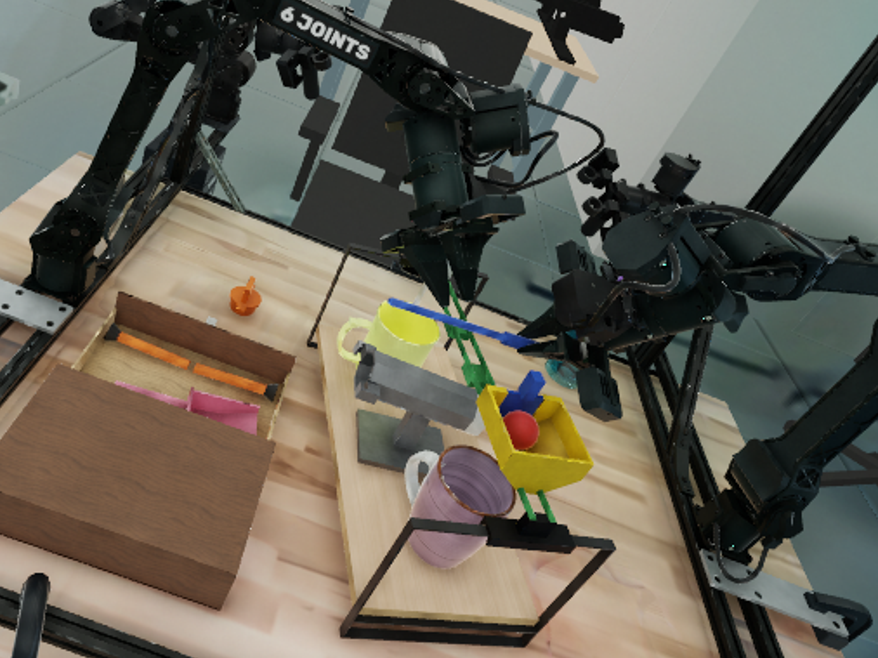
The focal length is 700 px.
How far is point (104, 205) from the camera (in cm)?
79.1
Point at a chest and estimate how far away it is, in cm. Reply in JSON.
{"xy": [108, 467], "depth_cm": 65.8}
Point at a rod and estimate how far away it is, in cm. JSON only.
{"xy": [512, 339], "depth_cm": 76.0}
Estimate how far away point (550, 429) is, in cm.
66.8
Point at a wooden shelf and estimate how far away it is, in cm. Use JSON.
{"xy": [363, 495], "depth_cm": 75.8}
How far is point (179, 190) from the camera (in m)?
1.193
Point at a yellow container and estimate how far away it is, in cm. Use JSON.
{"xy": [559, 459], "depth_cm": 60.1}
